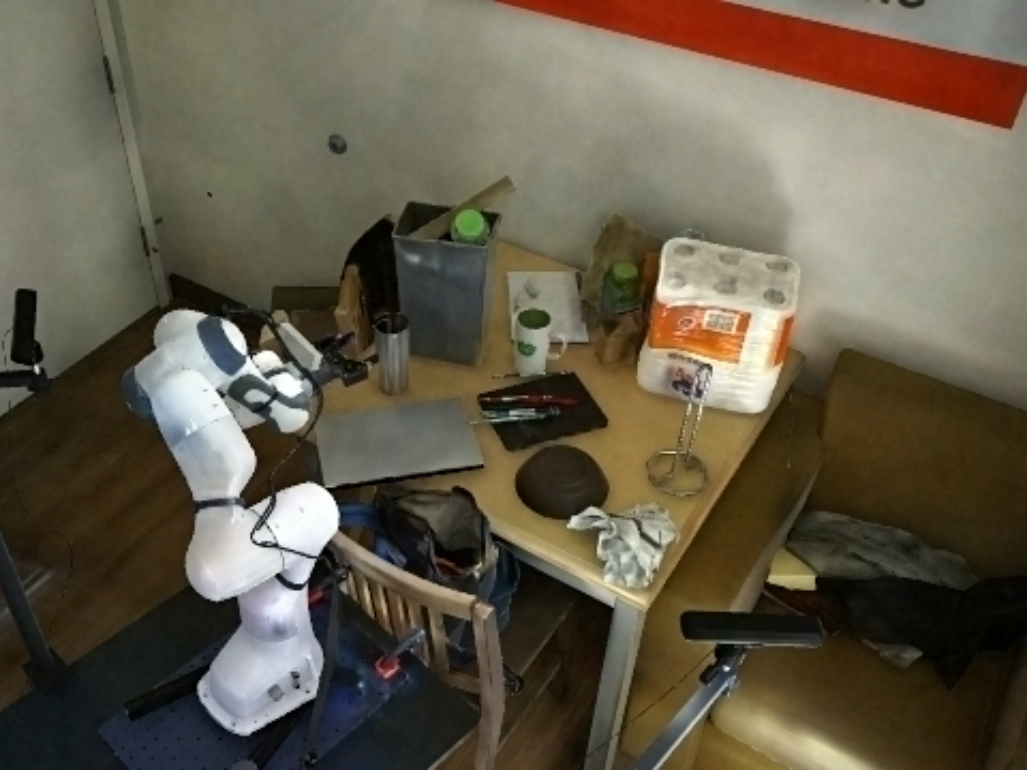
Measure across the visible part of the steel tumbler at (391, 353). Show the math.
Physical span ≈ 19.7 cm
Edges: (391, 312), (391, 395)
Span in the image = 395 - 312 = 83 px
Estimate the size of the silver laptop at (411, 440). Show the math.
Physical span ≈ 34.7 cm
Edges: (319, 454), (474, 432)
Span in the image = √((474 - 319)² + (454 - 432)²) = 157 px
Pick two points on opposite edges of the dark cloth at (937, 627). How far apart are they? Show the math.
Physical span ≈ 19.4 cm
Edges: (937, 586), (937, 678)
Span in the image = 678 - 586 = 92 px
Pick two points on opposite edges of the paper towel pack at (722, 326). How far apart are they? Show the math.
Physical span ≈ 29.8 cm
Edges: (650, 311), (786, 340)
Span in the image = √((786 - 650)² + (340 - 311)²) = 139 px
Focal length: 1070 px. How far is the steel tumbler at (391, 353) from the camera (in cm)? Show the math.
Depth = focal length · physical span / span in the image = 1070 · 19.7 / 83 = 254.0 cm
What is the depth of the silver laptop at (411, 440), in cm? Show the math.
Depth = focal length · physical span / span in the image = 1070 · 34.7 / 157 = 236.5 cm
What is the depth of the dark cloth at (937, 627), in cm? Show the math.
Depth = focal length · physical span / span in the image = 1070 · 19.4 / 92 = 225.6 cm
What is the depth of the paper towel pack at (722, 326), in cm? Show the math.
Depth = focal length · physical span / span in the image = 1070 · 29.8 / 139 = 229.4 cm
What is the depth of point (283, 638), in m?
1.76
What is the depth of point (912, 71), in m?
2.10
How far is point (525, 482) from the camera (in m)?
2.25
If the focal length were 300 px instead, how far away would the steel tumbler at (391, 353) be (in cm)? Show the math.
Depth = focal length · physical span / span in the image = 300 · 19.7 / 83 = 71.2 cm
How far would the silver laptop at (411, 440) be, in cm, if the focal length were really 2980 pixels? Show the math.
Depth = focal length · physical span / span in the image = 2980 · 34.7 / 157 = 658.6 cm
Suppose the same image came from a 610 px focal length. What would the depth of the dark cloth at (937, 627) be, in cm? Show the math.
Depth = focal length · physical span / span in the image = 610 · 19.4 / 92 = 128.6 cm
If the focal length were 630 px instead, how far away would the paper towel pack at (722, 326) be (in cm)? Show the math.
Depth = focal length · physical span / span in the image = 630 · 29.8 / 139 = 135.1 cm
